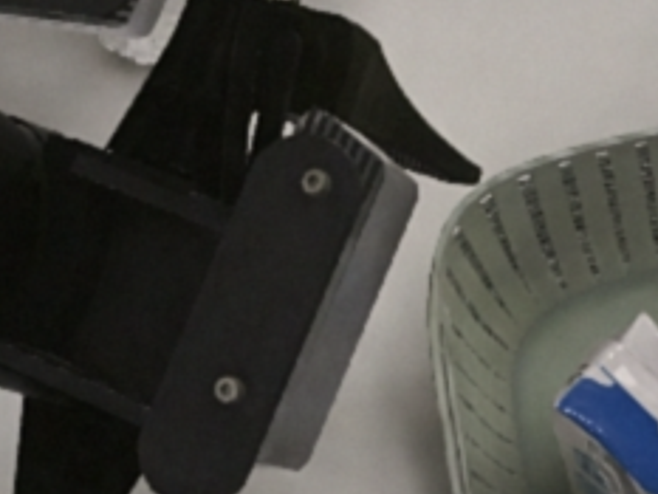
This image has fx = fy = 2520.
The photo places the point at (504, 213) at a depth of 28 inches.
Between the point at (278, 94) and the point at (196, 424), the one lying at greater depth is the point at (278, 94).
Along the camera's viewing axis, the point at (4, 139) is 20 inches out.
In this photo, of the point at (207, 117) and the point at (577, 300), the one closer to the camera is the point at (207, 117).
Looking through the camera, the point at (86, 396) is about 20 inches away.
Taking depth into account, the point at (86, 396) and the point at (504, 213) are 10 inches apart.
